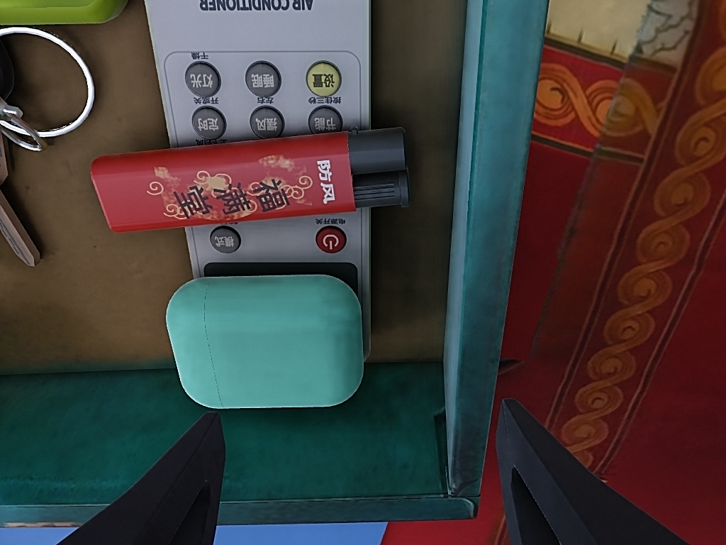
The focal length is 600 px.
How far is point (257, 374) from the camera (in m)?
0.173
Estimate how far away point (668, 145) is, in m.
0.177
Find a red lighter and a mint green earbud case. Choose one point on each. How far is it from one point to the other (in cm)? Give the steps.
Red lighter: pixel (193, 178), depth ≈ 15.3 cm
Mint green earbud case: pixel (303, 330), depth ≈ 16.5 cm
Offset across the image ≈ 4.8 cm
Depth offset = 16.5 − 15.3 = 1.2 cm
Distance = √(offset across the image² + depth offset²) = √(4.8² + 1.2²) = 4.9 cm
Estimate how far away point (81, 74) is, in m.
0.166
